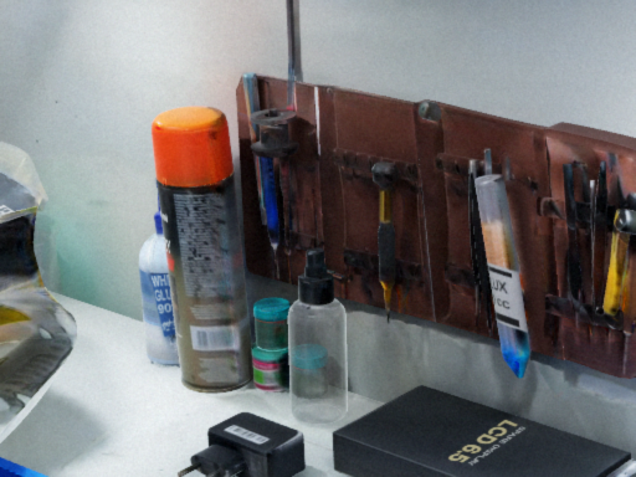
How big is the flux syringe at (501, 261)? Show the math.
Real size ≈ 13.4 cm
Opposite edges: (488, 175), (520, 378)
Size in the image = √((520 - 488)² + (378 - 175)²) = 206 px
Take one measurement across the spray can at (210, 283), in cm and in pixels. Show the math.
Real size ≈ 5.4 cm
Opposite edges: (170, 288), (244, 279)
Size in the image = √((244 - 170)² + (288 - 279)²) = 75 px
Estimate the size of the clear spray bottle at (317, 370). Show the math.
Real size ≈ 8.5 cm
Opposite edges: (316, 305), (319, 424)
Size in the image = √((319 - 316)² + (424 - 305)²) = 119 px
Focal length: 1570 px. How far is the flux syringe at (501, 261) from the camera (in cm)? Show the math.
Distance from the camera = focal length × real size / size in the image = 1570 × 13.4 / 206 = 102.1 cm
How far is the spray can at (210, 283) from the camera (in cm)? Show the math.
Distance from the camera = focal length × real size / size in the image = 1570 × 5.4 / 75 = 113.0 cm
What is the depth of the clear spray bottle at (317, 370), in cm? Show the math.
Distance from the camera = focal length × real size / size in the image = 1570 × 8.5 / 119 = 112.1 cm
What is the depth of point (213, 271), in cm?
112.3
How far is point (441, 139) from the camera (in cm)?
101.8
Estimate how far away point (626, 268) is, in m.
0.936
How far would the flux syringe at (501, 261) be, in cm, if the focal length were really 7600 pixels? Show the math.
Distance from the camera = focal length × real size / size in the image = 7600 × 13.4 / 206 = 494.4 cm
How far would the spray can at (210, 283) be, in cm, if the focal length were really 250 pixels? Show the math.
Distance from the camera = focal length × real size / size in the image = 250 × 5.4 / 75 = 18.0 cm
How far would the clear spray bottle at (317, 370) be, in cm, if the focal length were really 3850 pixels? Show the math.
Distance from the camera = focal length × real size / size in the image = 3850 × 8.5 / 119 = 275.0 cm
